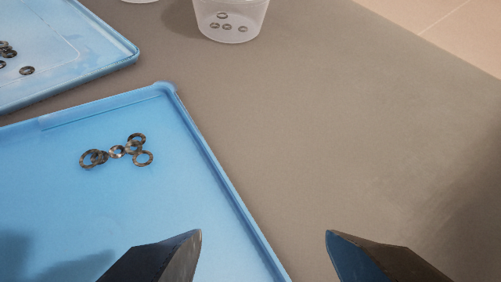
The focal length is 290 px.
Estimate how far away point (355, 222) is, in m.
0.236
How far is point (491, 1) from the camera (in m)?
1.014
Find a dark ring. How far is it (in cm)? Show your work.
Position in the image: (133, 160)
Endpoints: (132, 158), (153, 158)
Apparent size = 153 - 132 = 21 px
Real size ≈ 1.7 cm
Depth = focal length * real size / apparent size = 290 * 1.7 / 21 = 23.5 cm
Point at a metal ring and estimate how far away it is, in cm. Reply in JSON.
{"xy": [100, 157], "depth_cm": 24.3}
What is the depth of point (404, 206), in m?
0.251
